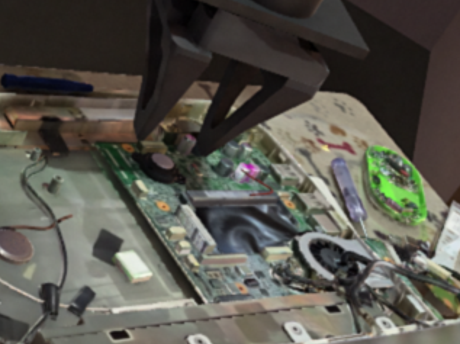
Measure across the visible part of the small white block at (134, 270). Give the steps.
True span ≈ 1.7 cm
Opposite edges: (120, 252), (143, 281)
Apparent span = √((143 - 120)² + (281 - 252)²) = 37 px
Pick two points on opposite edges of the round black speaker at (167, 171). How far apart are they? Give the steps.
True span ≈ 3.2 cm
Opposite edges: (132, 154), (186, 181)
Apparent span = √((186 - 132)² + (181 - 154)²) = 60 px
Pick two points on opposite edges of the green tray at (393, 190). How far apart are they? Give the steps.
True span ≈ 6.1 cm
Opposite edges: (362, 153), (426, 217)
Apparent span = √((426 - 362)² + (217 - 153)²) = 91 px
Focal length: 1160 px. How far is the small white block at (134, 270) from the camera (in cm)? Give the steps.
Depth = focal length · true span / apparent span = 1160 · 1.7 / 37 = 53.3 cm
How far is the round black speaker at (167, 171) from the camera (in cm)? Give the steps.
Depth = focal length · true span / apparent span = 1160 · 3.2 / 60 = 61.9 cm
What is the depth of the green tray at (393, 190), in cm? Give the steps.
Depth = focal length · true span / apparent span = 1160 · 6.1 / 91 = 77.8 cm
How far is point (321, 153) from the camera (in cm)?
75.0
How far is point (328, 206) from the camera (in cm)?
66.2
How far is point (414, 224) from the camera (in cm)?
72.5
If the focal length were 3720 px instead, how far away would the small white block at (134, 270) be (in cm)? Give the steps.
Depth = focal length · true span / apparent span = 3720 · 1.7 / 37 = 170.9 cm
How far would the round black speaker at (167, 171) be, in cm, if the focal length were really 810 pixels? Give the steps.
Depth = focal length · true span / apparent span = 810 · 3.2 / 60 = 43.2 cm
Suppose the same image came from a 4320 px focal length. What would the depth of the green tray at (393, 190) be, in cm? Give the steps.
Depth = focal length · true span / apparent span = 4320 · 6.1 / 91 = 289.6 cm
